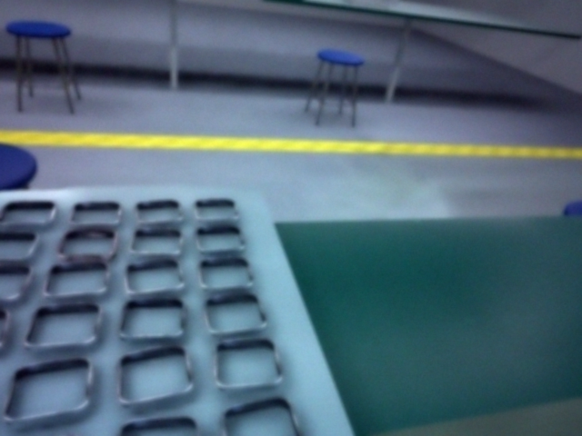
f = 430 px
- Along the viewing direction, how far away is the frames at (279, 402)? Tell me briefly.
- That's 26.0 cm.
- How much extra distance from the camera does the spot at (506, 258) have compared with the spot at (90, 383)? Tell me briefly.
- That's about 26.0 cm.
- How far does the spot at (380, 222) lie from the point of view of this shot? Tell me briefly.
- It's 54.0 cm away.
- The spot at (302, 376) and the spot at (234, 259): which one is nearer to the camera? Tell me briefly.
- The closer one is the spot at (302, 376).
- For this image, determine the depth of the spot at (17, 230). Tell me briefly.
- Around 36.9 cm.
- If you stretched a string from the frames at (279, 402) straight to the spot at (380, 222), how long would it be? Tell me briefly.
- Somewhere around 32.2 cm.
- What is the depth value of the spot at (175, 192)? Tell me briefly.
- Approximately 46.4 cm.
